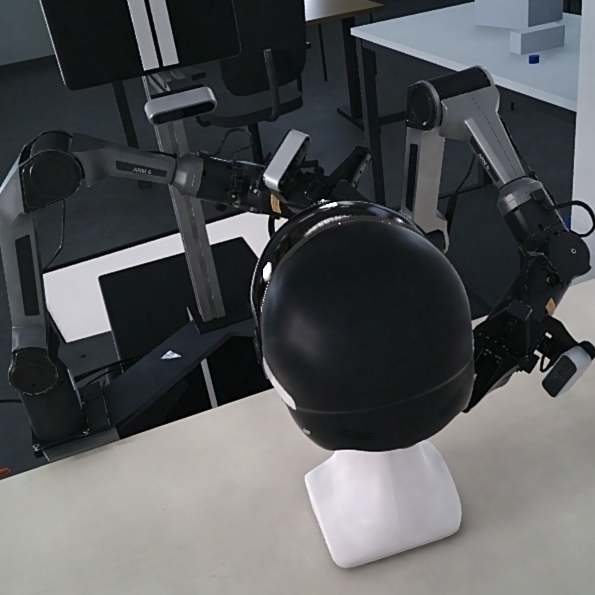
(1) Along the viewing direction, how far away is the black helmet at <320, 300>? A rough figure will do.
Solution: approximately 65 cm
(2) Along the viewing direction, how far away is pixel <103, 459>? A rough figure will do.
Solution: approximately 105 cm
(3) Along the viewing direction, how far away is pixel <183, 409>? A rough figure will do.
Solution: approximately 164 cm
